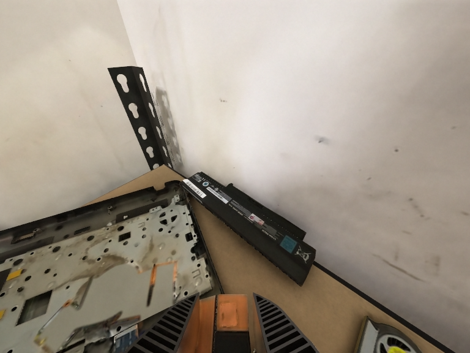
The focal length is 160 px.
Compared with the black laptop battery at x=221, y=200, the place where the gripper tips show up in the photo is lower.
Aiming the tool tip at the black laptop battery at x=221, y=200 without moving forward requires 1.3cm left and 5.7cm up.
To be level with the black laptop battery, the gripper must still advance 11.9cm.
